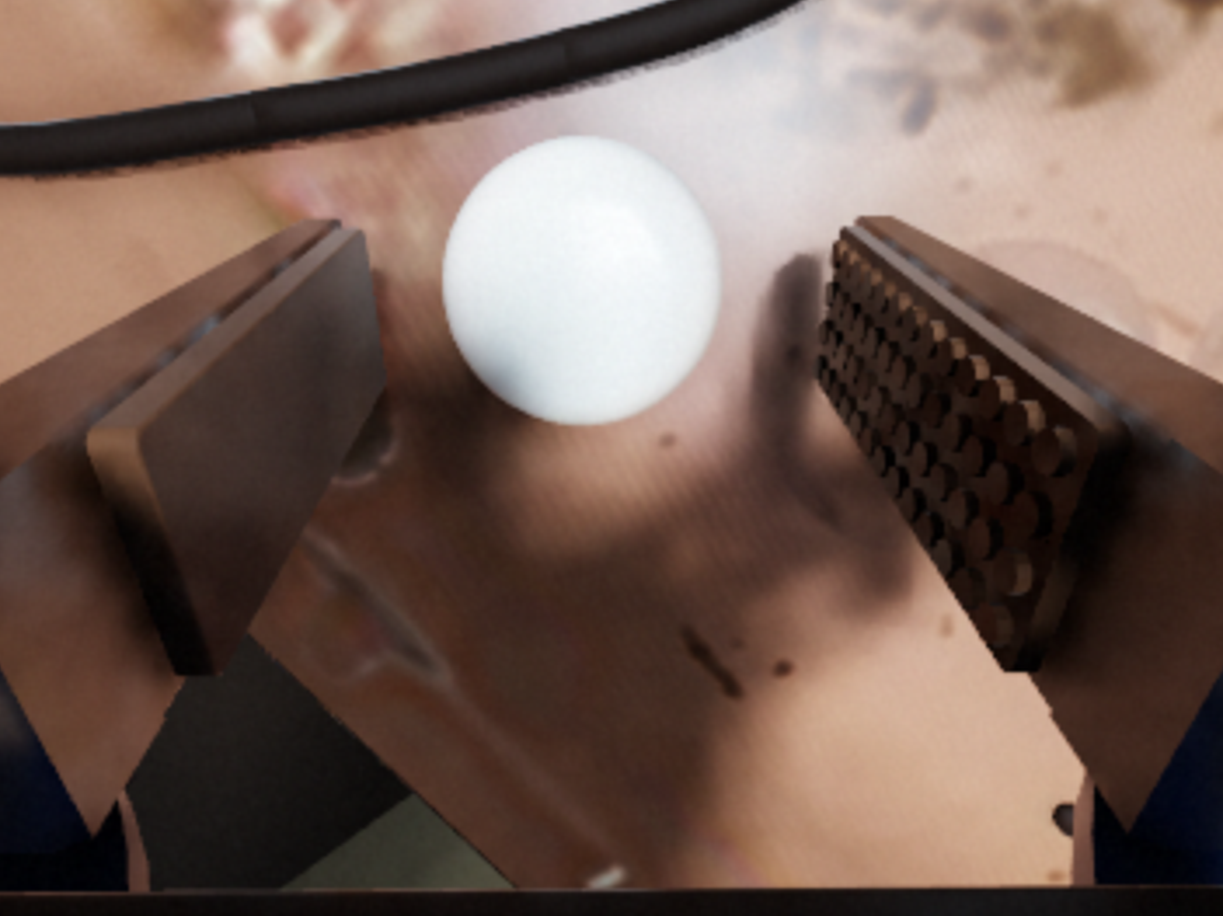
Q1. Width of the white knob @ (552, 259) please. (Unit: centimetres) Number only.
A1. 3.6

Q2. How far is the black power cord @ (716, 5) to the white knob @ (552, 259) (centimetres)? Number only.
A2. 3.9

